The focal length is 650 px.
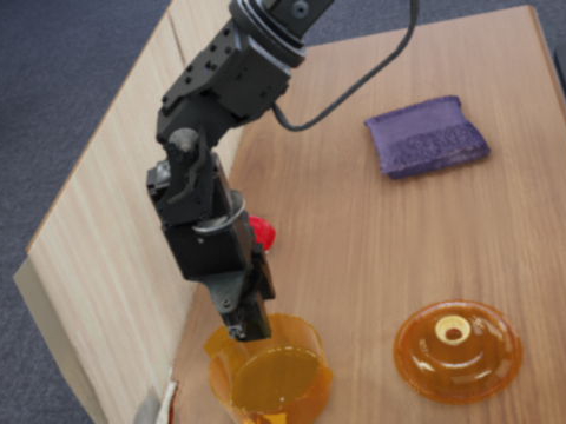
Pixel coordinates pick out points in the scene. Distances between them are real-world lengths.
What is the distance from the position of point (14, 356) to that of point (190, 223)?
1.410m

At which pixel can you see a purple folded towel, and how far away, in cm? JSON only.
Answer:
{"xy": [447, 131], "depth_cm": 63.0}

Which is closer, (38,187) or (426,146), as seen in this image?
(426,146)

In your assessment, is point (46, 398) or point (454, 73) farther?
point (46, 398)

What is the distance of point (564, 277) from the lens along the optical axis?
49.0cm

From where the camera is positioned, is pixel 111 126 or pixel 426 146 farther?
pixel 426 146

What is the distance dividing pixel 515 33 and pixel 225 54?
0.531 metres

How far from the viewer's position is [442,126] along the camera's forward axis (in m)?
0.639

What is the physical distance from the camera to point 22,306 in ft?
5.779

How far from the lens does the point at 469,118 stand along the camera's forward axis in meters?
0.662

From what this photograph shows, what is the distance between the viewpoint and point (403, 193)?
60.7 centimetres

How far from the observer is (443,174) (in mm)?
610

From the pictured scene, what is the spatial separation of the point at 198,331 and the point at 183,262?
5.29 inches

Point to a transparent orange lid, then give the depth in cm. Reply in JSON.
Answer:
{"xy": [464, 371], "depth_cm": 43.7}

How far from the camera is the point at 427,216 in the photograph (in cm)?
57.7

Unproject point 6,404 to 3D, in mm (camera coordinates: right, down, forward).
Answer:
(-645, 449, 1517)

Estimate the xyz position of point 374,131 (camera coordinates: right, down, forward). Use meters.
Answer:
(0.093, -0.083, 0.669)

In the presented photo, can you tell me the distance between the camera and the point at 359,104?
73.7 cm

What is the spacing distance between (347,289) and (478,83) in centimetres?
30.3
